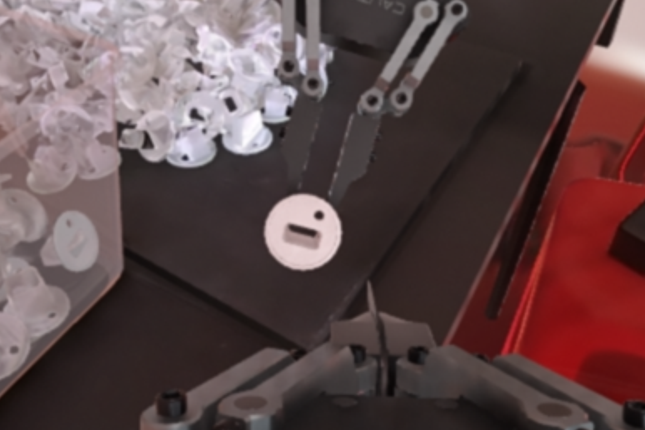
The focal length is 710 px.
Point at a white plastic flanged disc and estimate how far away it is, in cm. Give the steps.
Pixel: (301, 258)
Edge pixels: (266, 231), (340, 231)
Apparent size = 340 - 266 = 74 px
Real size: about 3.3 cm
Distance = focal length * real size / apparent size = 710 * 3.3 / 74 = 31.7 cm
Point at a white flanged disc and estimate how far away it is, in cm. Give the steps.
Pixel: (204, 151)
Edge pixels: (191, 124), (191, 167)
Apparent size = 167 - 124 = 43 px
Real size: about 2.9 cm
Distance = focal length * real size / apparent size = 710 * 2.9 / 43 = 47.9 cm
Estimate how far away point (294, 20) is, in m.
0.311
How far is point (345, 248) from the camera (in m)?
0.412
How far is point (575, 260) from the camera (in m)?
0.800
